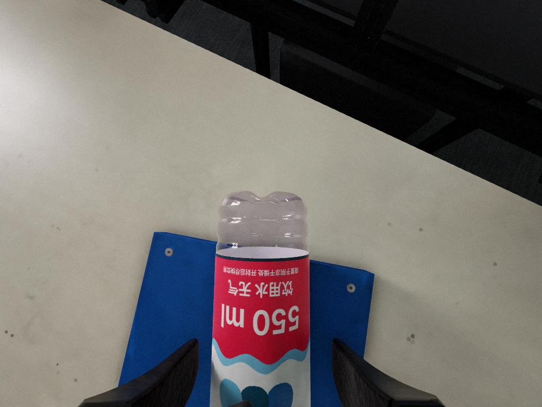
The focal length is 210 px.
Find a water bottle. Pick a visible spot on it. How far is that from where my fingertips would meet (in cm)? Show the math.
Where the fingertips would meet: pixel (264, 354), depth ≈ 14.0 cm
Water bottle: pixel (278, 349), depth ≈ 11.0 cm
Forward = object depth − fingertip depth = 11.0 − 14.0 = -3.0 cm
Right of the fingertips ≈ 0.8 cm
Down from the fingertips ≈ -2.4 cm
Total distance = √(forward² + right² + down²) = √((-3.0)² + 0.8² + (-2.4)²) = 3.9 cm
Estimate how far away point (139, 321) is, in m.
0.173
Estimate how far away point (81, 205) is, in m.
0.209
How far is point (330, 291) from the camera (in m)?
0.170
